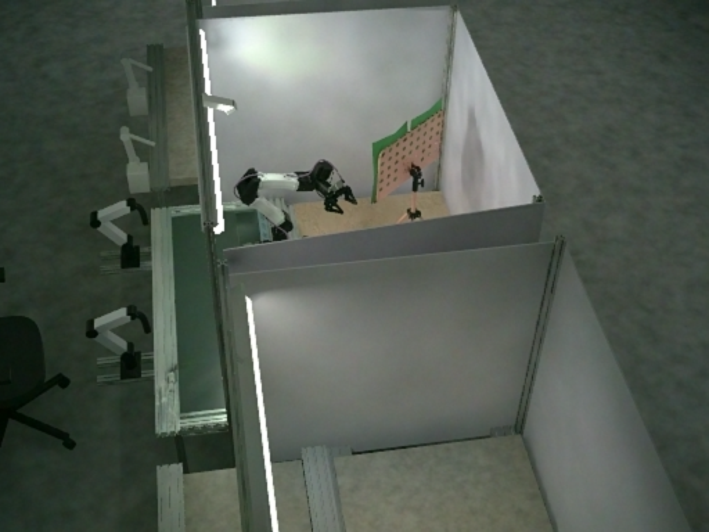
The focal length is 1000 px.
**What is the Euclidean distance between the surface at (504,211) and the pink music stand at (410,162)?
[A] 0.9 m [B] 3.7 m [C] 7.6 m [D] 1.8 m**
[A]

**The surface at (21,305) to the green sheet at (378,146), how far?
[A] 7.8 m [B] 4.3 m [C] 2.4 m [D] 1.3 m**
[C]

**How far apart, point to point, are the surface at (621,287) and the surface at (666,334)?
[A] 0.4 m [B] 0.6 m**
[A]

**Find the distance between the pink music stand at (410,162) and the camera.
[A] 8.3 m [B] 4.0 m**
[B]

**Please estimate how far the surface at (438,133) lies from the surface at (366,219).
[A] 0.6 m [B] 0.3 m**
[A]

